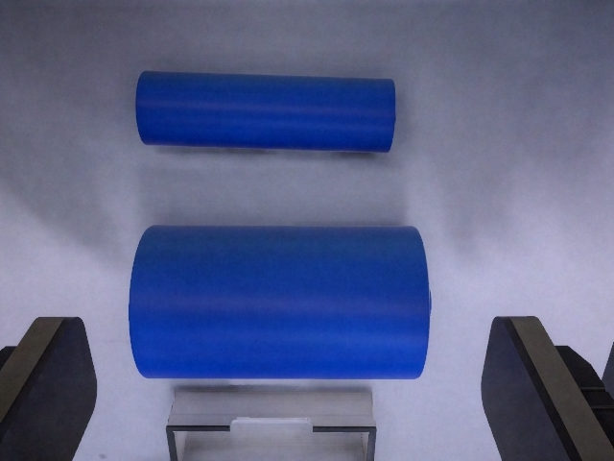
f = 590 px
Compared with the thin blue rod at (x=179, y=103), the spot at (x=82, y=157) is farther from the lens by 2.0 cm.
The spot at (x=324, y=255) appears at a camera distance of 11.5 cm.
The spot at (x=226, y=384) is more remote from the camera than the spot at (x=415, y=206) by 2.6 cm.
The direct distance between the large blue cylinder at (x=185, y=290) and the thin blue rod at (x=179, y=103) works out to 3.5 cm.
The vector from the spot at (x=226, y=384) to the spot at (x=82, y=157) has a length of 7.2 cm.
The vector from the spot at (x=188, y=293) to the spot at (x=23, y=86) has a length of 5.7 cm.
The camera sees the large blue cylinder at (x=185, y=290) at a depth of 11.1 cm.
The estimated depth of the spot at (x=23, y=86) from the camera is 12.2 cm.
